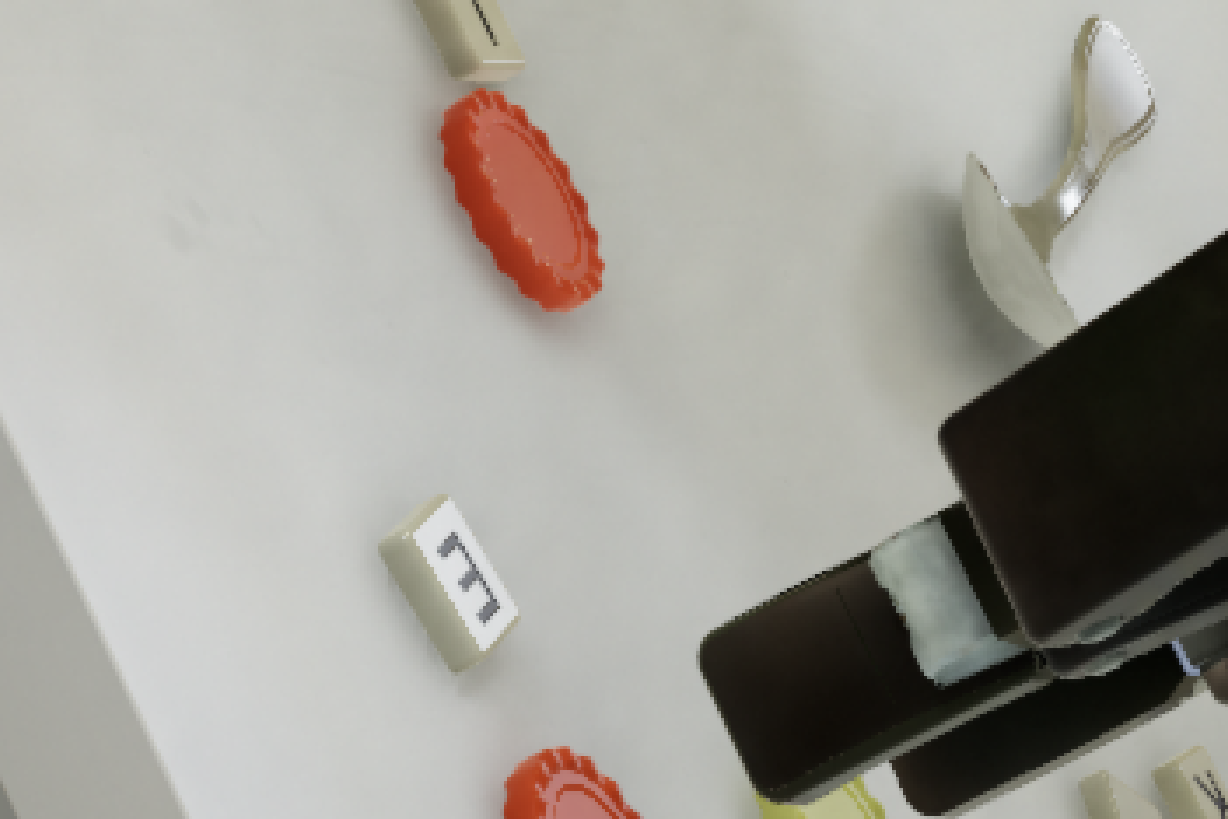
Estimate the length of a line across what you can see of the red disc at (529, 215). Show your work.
True size ≈ 3.2 cm
Opposite edges: (468, 94), (575, 307)
Size in pixels = √((575 - 468)² + (307 - 94)²) = 238 px
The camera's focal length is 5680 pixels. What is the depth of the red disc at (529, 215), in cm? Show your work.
Depth = focal length · true size / size in pixels = 5680 · 3.2 / 238 = 76.4 cm
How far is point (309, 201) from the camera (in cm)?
71.9
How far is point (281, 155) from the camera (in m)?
0.719
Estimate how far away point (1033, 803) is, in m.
0.841
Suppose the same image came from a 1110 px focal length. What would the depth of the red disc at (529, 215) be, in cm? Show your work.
Depth = focal length · true size / size in pixels = 1110 · 3.2 / 238 = 14.9 cm
